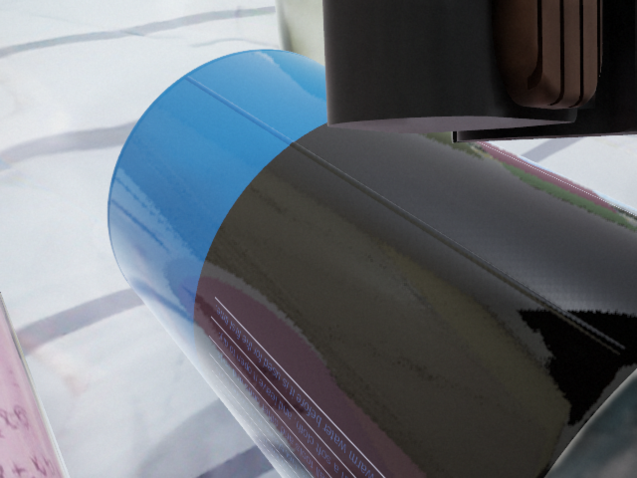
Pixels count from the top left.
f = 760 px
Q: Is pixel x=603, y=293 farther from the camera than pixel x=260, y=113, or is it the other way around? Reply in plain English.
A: Pixel x=260, y=113 is further.
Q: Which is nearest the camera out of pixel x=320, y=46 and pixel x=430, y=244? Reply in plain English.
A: Pixel x=430, y=244 sits closer.
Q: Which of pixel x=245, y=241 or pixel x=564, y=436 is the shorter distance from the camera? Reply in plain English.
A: Going with pixel x=564, y=436.
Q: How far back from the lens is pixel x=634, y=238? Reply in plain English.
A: Looks like 3.6 inches.
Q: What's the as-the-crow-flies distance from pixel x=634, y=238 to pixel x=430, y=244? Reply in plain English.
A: Best guess: 1.0 inches.
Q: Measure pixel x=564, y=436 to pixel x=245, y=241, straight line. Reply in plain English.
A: approx 2.3 inches
